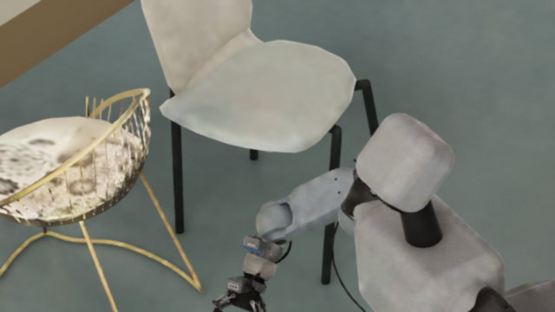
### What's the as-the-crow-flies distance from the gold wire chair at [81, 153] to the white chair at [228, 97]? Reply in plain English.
approx 0.62 m

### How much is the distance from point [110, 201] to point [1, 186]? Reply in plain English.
It comes to 0.26 m.

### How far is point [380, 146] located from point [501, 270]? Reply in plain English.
Best guess: 0.36 m.

